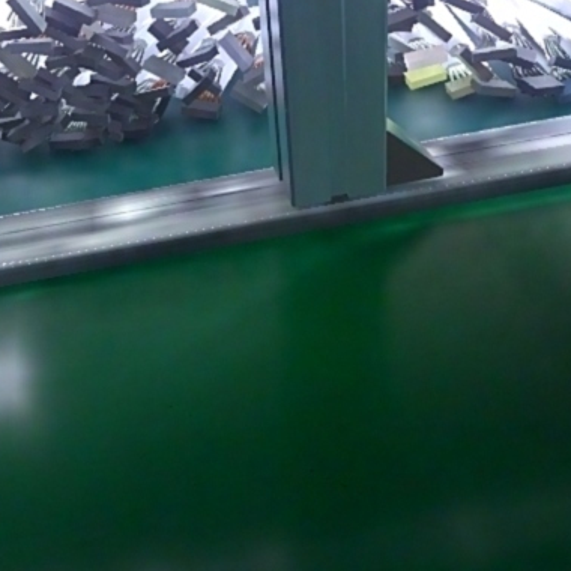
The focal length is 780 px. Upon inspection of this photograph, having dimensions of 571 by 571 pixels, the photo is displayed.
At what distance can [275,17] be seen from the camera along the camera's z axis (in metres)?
0.32

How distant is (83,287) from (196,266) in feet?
0.17

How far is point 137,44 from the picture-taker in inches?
17.52

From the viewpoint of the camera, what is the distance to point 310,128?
34.8 cm

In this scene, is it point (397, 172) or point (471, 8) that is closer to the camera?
point (397, 172)

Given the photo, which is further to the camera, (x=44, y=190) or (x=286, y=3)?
(x=44, y=190)

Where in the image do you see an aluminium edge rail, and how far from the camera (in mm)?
(257, 199), 383 mm

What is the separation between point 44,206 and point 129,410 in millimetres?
152

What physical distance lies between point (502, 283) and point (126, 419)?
6.41 inches

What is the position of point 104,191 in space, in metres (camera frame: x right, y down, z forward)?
(-0.094, -0.049, 0.399)

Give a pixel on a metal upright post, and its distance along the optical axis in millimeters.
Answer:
(325,56), 331 millimeters

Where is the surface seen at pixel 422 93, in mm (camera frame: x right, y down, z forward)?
(78, -111, 466)

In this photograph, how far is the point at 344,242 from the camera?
1.198 feet

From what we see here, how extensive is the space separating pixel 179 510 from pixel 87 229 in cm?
16.9

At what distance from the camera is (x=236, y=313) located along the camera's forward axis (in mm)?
328

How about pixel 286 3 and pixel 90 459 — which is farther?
pixel 286 3

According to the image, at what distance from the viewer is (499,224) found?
36.9cm

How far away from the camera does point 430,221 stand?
1.230ft

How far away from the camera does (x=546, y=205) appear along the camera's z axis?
1.247 ft
